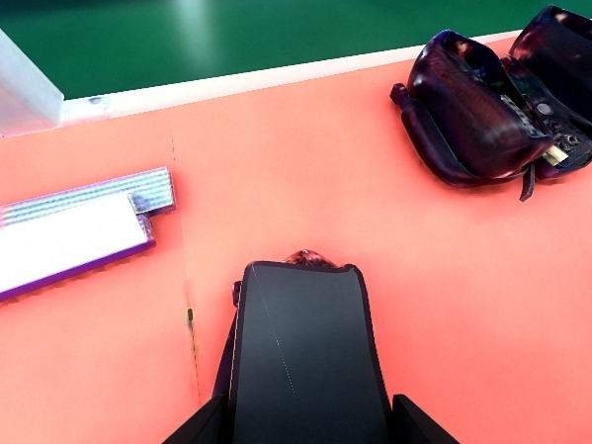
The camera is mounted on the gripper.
1. In the wrist camera image, what side-to-side and up-down translation aligns the tool tip with the black housing near 458,143? Measure in metres. Answer in a sentence.
Correction is 0.093 metres to the right and 0.081 metres up.
2. In the left-right direction, how far is the white flat block near 104,223 from the fingers? Measure in metres. Tell me briefly.
Approximately 0.110 metres to the left.
3. The black housing near 458,143 — how far ahead of the fingertips along the approach axis? Measure in metres. Tell me briefly.
Estimated 0.107 metres.
4. Along the tool's pointing axis, how far past the tip is the white flat block near 104,223? Measure in metres. Tell me briefly.
About 0.077 metres.
